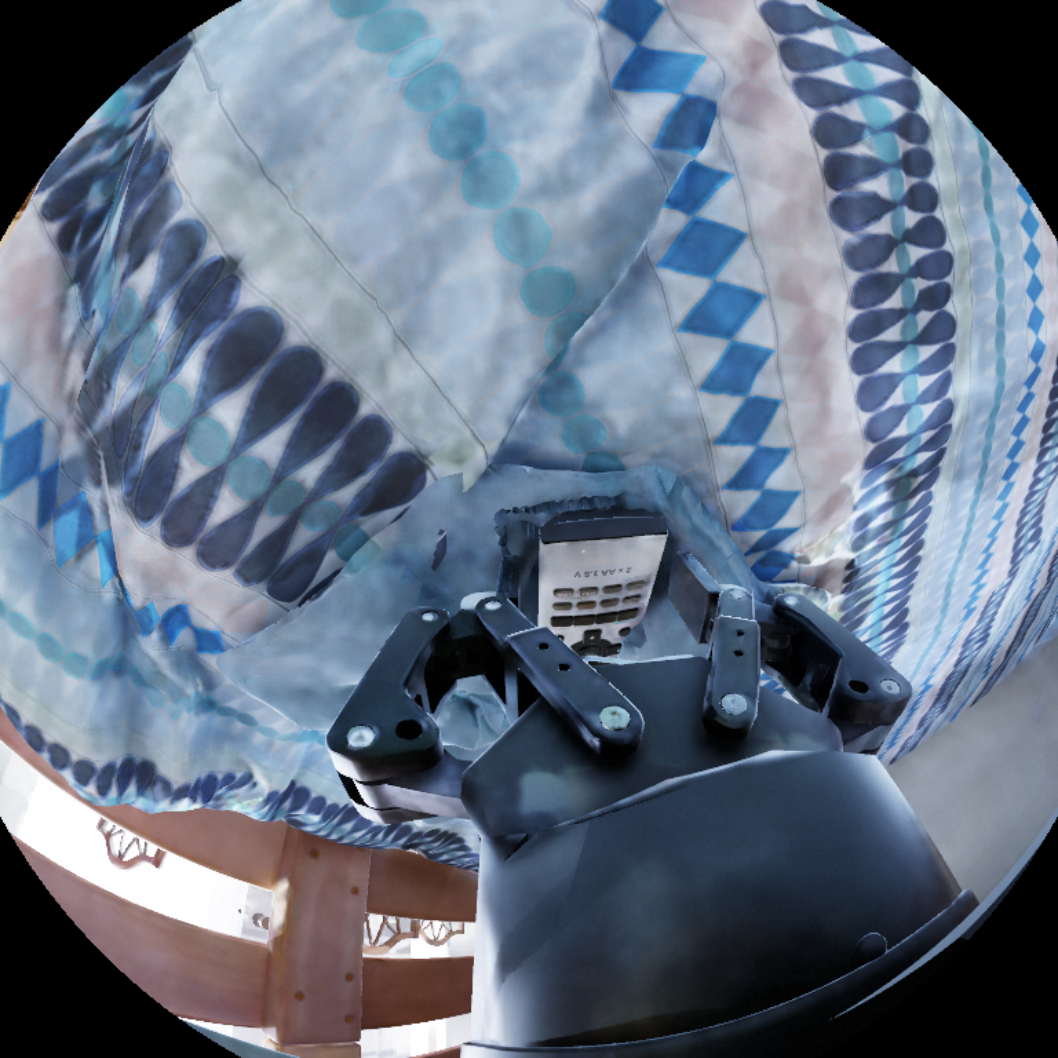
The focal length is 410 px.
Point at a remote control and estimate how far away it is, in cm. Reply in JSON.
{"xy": [605, 599], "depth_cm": 17.2}
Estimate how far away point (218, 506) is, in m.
0.115
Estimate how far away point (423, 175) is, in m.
0.083
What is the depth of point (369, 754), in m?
0.066
